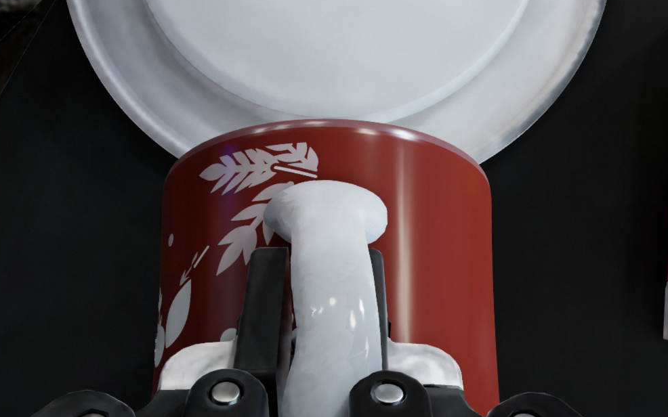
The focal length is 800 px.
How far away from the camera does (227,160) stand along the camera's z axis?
18.7 centimetres

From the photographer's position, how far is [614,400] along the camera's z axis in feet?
0.867

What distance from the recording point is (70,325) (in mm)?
273

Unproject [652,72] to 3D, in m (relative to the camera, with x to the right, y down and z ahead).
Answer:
(0.110, -0.047, 0.275)

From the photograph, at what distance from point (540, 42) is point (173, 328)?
163 millimetres

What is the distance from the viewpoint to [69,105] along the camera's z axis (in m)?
0.281

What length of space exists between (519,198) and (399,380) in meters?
0.165

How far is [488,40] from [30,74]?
0.523ft

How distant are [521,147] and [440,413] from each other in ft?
0.552

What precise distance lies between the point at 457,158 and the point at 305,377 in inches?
3.60

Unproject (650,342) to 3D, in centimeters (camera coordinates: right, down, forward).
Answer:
(10.5, 4.5, 26.6)

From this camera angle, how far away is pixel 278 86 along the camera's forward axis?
0.868 ft

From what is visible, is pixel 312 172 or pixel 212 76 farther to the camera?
pixel 212 76

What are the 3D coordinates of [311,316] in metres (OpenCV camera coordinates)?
(-0.004, 0.017, 0.125)

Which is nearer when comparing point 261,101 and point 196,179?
point 196,179

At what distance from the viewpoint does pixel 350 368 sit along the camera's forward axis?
0.393ft

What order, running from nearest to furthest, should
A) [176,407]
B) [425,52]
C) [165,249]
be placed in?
[176,407] < [165,249] < [425,52]

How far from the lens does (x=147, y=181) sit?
27.7 cm

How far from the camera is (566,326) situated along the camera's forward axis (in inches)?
10.52

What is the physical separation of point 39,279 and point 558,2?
7.96 inches

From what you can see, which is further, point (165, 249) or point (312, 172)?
point (165, 249)

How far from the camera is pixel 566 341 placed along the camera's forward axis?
267mm

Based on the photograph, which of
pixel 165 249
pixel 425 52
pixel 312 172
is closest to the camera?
pixel 312 172
